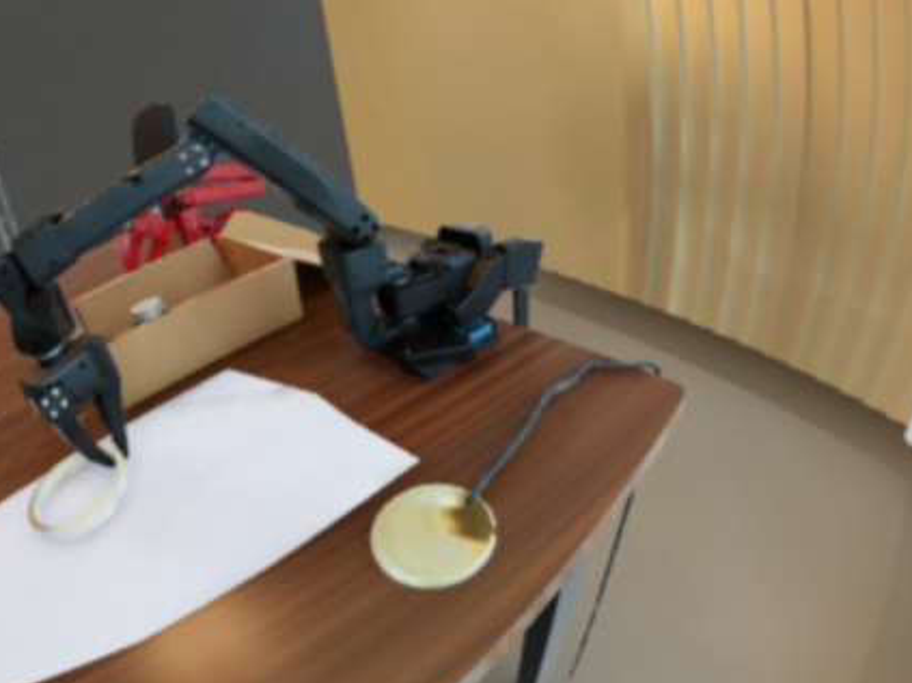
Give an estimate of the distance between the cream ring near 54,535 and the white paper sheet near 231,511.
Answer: It comes to 13.5 cm.
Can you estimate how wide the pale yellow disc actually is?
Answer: Around 6.4 cm, I'd say.
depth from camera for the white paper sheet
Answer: 27.3 cm or so.
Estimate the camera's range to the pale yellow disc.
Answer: Somewhere near 22.7 cm.
